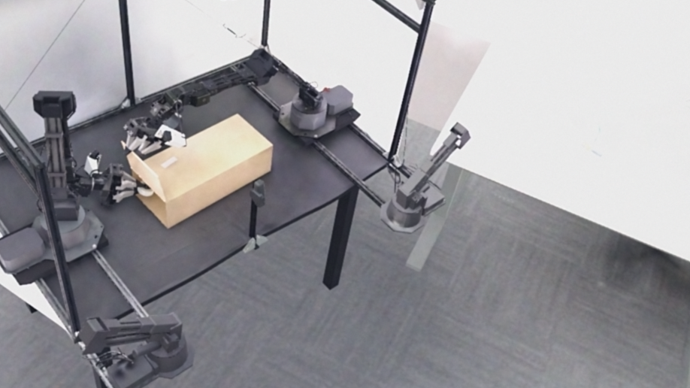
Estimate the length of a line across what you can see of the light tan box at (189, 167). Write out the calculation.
Physical size ≈ 43.7 cm
Edges: (137, 197), (256, 130)
Apparent size = √((256 − 137)² + (197 − 130)²) = 137 px
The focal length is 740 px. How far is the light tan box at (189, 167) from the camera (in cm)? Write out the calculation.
Depth = focal length × physical size / apparent size = 740 × 43.7 / 137 = 236.0 cm
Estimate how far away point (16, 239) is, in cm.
206.9
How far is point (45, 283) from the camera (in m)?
2.08
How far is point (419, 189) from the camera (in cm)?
232.3
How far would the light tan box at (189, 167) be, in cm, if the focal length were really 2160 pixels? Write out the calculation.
Depth = focal length × physical size / apparent size = 2160 × 43.7 / 137 = 689.0 cm
